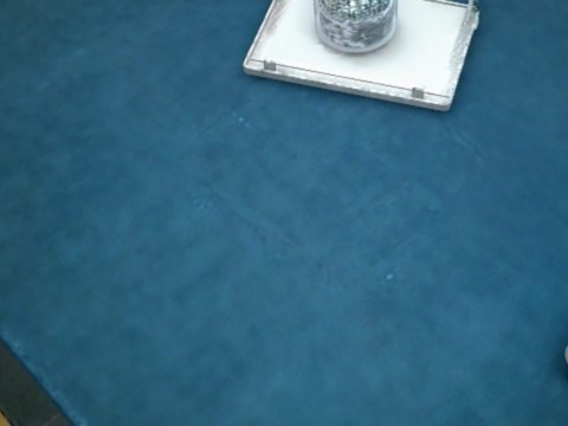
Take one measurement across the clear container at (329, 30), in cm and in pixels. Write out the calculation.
Physical size ≈ 5.6 cm
Opposite edges: (314, 26), (396, 26)
Apparent size = 396 − 314 = 82 px
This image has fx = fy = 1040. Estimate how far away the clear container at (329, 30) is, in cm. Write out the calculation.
Depth = focal length × physical size / apparent size = 1040 × 5.6 / 82 = 71.0 cm
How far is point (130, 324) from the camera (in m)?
0.60
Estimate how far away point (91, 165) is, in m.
0.67
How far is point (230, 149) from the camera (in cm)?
67.2
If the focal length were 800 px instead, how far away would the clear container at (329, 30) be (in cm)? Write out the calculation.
Depth = focal length × physical size / apparent size = 800 × 5.6 / 82 = 54.6 cm
